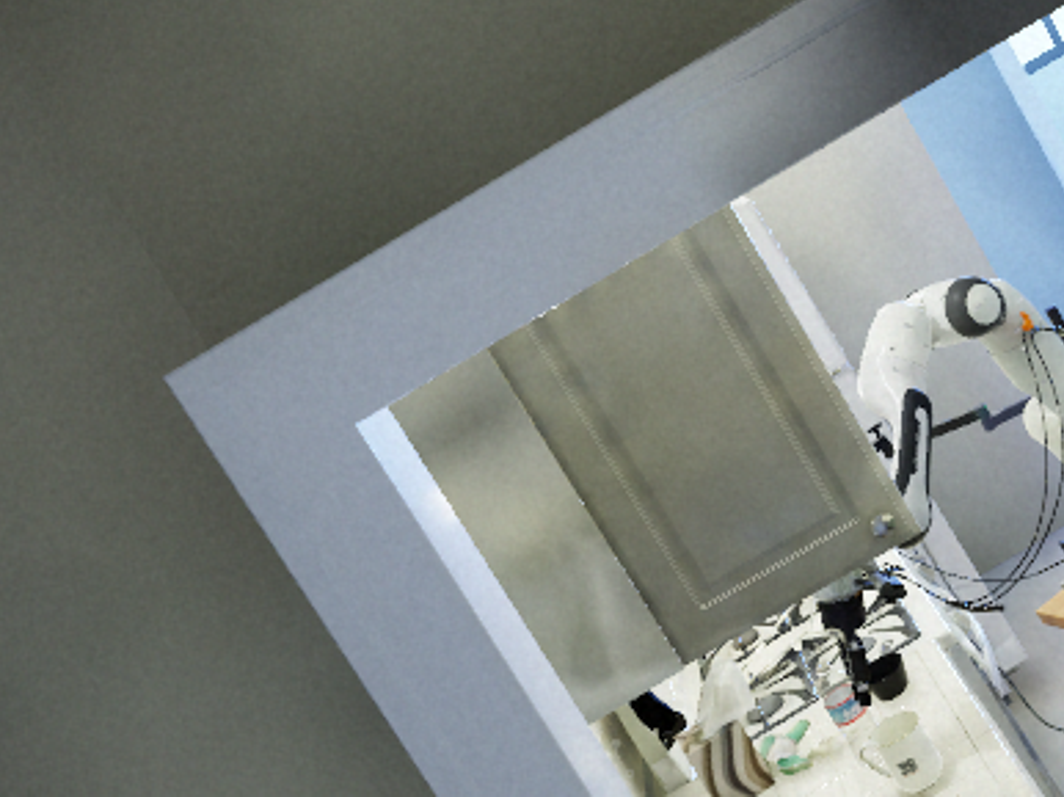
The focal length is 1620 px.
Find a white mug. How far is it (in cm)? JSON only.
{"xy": [897, 732], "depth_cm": 258.9}
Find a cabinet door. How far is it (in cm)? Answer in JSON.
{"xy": [668, 450], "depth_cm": 218.0}
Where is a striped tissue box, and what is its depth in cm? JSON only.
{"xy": [720, 770], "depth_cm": 281.5}
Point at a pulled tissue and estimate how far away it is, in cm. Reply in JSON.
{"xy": [731, 696], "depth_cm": 285.4}
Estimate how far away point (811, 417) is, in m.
2.17
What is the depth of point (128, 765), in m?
1.03
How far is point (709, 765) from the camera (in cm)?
281.1
